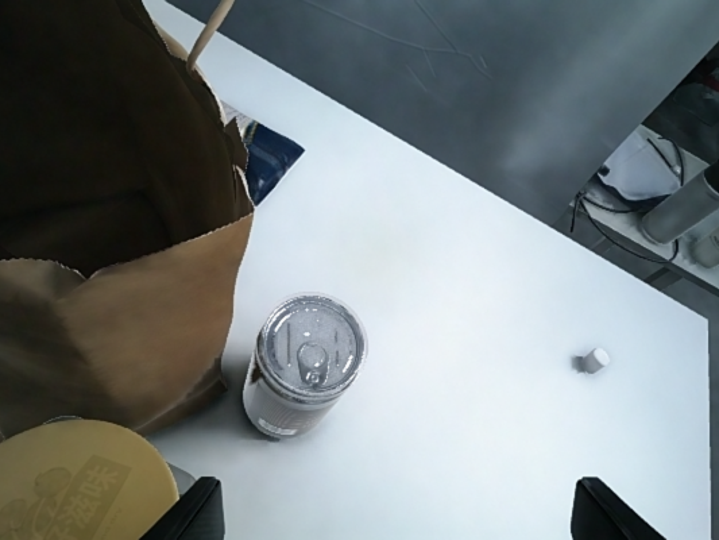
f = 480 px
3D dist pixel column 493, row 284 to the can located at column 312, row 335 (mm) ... 290
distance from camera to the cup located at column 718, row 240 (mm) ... 844
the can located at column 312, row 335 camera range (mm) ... 308
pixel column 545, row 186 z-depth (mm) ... 837
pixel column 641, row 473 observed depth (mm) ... 461
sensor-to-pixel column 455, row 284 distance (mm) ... 518
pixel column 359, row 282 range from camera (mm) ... 484
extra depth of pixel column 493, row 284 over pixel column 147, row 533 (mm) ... 415
